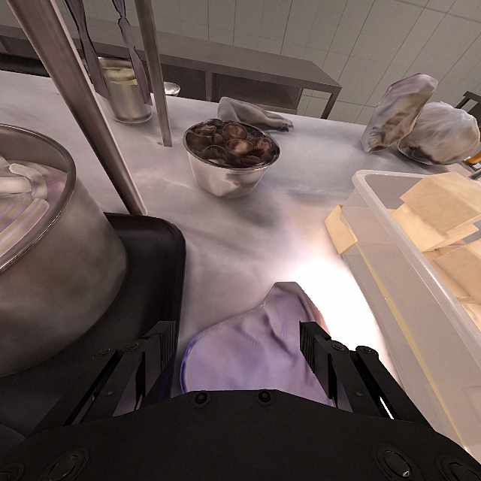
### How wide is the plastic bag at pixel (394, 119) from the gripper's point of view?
Approx. 12.6 centimeters

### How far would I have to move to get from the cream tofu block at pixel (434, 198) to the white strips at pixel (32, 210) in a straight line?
Approx. 42.9 centimeters

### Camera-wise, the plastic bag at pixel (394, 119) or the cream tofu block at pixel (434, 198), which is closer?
The cream tofu block

